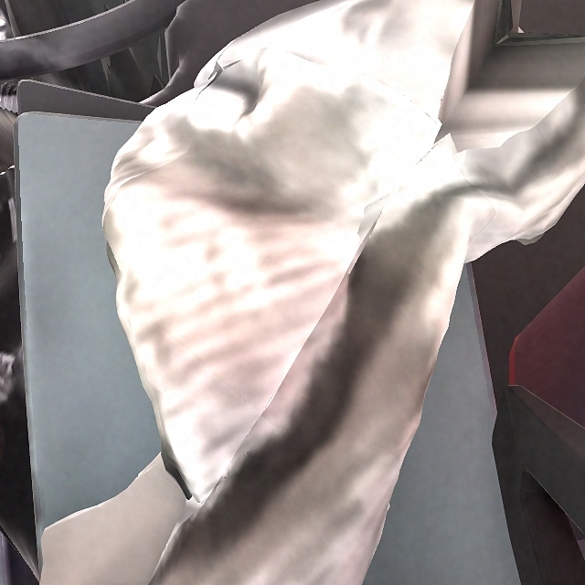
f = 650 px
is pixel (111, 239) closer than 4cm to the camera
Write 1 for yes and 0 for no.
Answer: 0
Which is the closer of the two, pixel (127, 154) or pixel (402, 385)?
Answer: Pixel (402, 385).
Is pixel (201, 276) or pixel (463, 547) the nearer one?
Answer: Pixel (201, 276).
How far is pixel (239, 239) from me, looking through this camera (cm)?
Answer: 9.5cm.
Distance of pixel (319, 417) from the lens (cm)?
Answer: 9.0cm.
